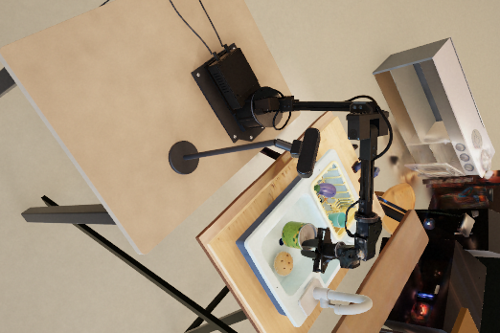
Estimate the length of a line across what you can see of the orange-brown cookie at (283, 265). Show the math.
Physical size ~ 5.8 cm
Edge pixels: (283, 250), (283, 275)
Size in pixels = 275 - 250 = 25 px
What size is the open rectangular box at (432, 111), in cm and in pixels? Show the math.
Physical size ~ 85.4 cm
Edge pixels: (411, 48), (455, 175)
Size in pixels = sqrt((455 - 411)**2 + (175 - 48)**2) = 134 px
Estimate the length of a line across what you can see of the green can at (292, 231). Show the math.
Physical size ~ 6.4 cm
Edge pixels: (290, 247), (294, 221)
Size in pixels = sqrt((294 - 290)**2 + (247 - 221)**2) = 26 px
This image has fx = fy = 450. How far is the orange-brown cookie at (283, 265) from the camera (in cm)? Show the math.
Depth = focal length * physical size / size in pixels = 450 * 5.8 / 25 = 104.4 cm
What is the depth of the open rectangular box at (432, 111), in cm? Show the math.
Depth = focal length * physical size / size in pixels = 450 * 85.4 / 134 = 286.8 cm
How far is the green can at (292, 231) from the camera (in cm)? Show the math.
Depth = focal length * physical size / size in pixels = 450 * 6.4 / 26 = 110.8 cm
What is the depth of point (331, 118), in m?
1.394
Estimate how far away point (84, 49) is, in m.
0.891
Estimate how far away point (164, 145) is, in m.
0.988
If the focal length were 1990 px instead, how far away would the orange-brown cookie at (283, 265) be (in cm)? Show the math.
Depth = focal length * physical size / size in pixels = 1990 * 5.8 / 25 = 461.7 cm
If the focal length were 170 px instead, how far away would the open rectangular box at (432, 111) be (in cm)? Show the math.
Depth = focal length * physical size / size in pixels = 170 * 85.4 / 134 = 108.3 cm
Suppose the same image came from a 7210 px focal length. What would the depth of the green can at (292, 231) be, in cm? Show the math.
Depth = focal length * physical size / size in pixels = 7210 * 6.4 / 26 = 1774.8 cm
